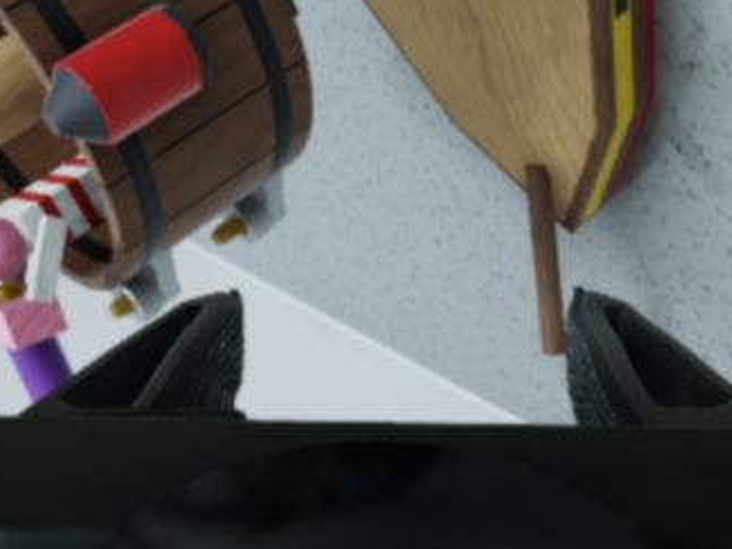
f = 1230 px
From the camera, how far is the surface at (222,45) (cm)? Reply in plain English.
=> The camera is separated from the surface at (222,45) by 26.1 cm.
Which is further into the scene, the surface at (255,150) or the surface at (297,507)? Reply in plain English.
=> Given the surface at (255,150) and the surface at (297,507), the farther one from the lens is the surface at (255,150).
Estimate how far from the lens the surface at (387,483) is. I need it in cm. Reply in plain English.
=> Measured from the camera, the surface at (387,483) is 9.1 cm away.
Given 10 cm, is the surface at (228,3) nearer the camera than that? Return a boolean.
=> False
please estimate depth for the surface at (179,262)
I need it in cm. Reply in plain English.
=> From the viewpoint of this photo, the surface at (179,262) is 72.8 cm away.
